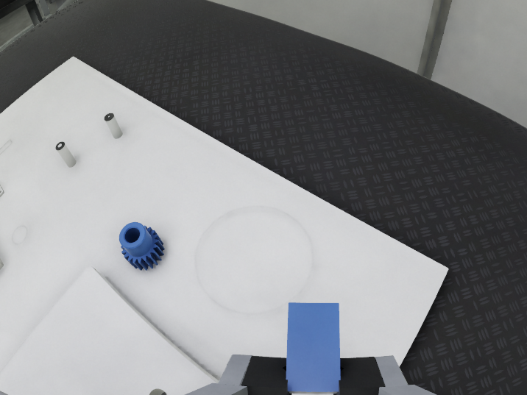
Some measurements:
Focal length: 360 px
The lateral shift required before the jaws line up with the small blue gear seen at <141, 241> is 8.4 cm left.
To line the gripper up with the small blue gear seen at <141, 241> in its own frame, it must move 2.2 cm up.
The gripper's remaining advance to be level with the small blue gear seen at <141, 241> is 7.7 cm.
